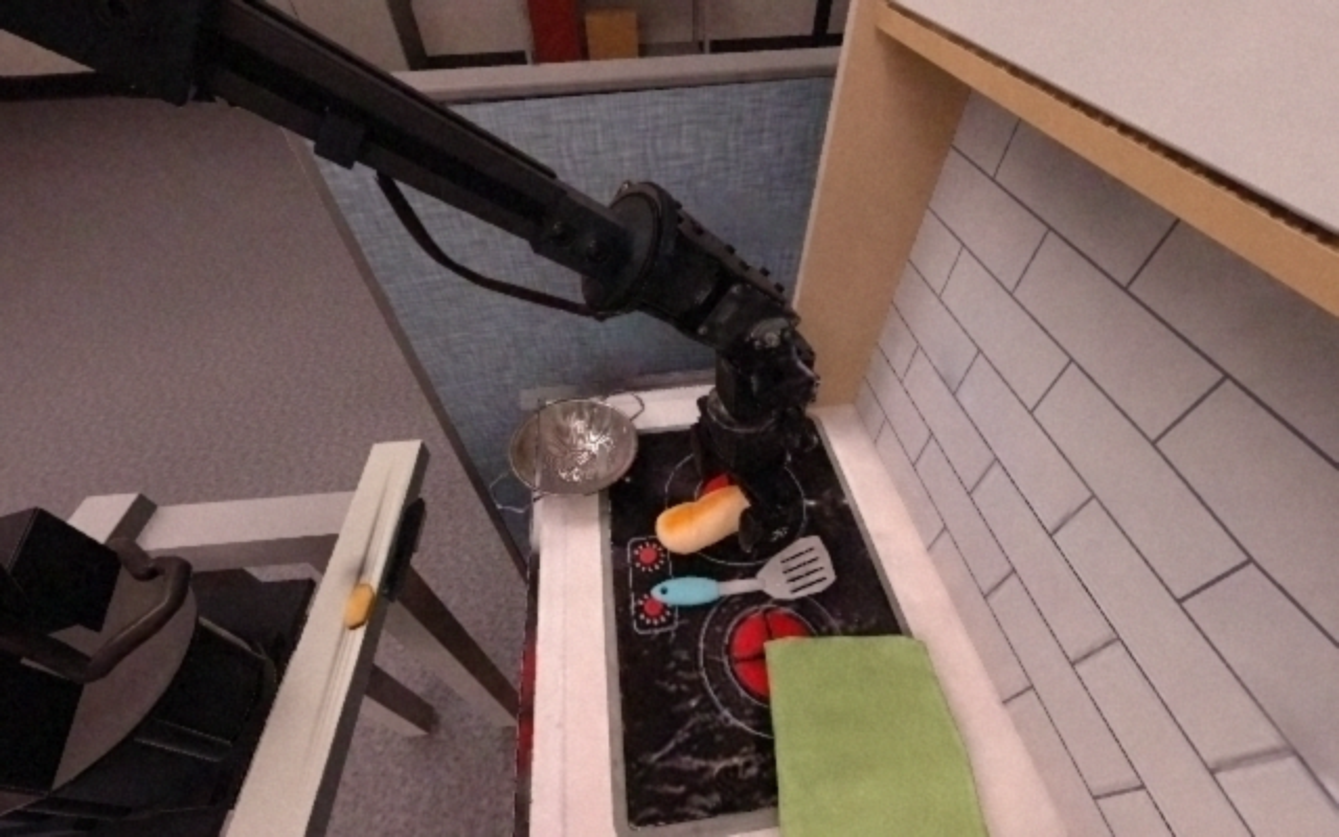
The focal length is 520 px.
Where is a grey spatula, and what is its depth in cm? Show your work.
Location: (699, 586)
Edge pixels: (684, 604), (830, 558)
Apparent span = sqrt((830 - 684)^2 + (604 - 558)^2) = 153 px
Physical span: about 10.3 cm
Depth = focal length * physical span / apparent span = 520 * 10.3 / 153 = 35.0 cm
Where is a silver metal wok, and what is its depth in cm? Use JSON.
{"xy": [565, 442], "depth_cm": 44.1}
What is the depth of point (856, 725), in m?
0.29
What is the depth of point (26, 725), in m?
0.20
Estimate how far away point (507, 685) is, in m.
0.81
